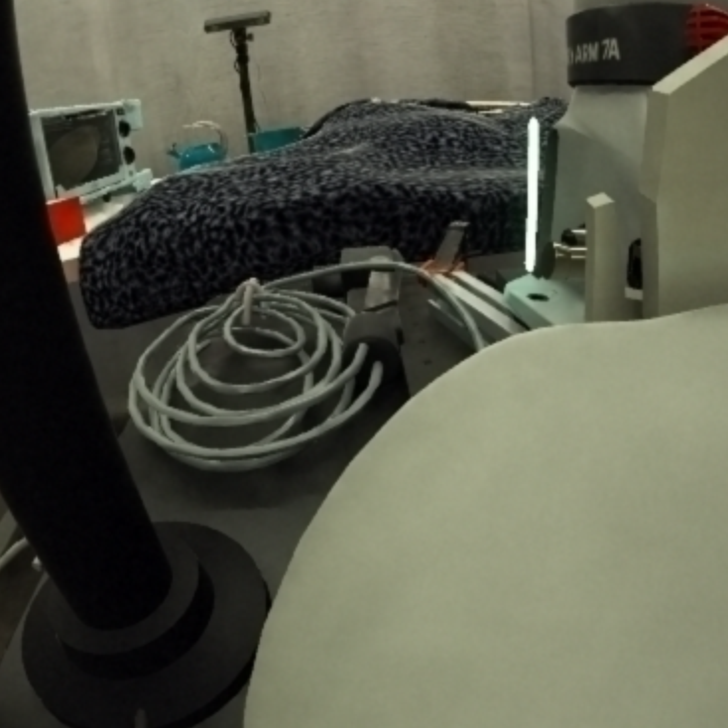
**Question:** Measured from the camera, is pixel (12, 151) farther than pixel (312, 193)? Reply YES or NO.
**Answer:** NO

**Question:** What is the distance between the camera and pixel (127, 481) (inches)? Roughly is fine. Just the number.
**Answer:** 5

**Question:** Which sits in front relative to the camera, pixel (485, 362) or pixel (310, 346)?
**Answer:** pixel (485, 362)

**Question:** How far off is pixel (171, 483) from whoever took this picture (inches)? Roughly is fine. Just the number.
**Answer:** 8

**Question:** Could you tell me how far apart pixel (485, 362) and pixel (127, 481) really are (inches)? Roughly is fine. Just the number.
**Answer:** 4

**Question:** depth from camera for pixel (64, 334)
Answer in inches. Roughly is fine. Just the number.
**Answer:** 4

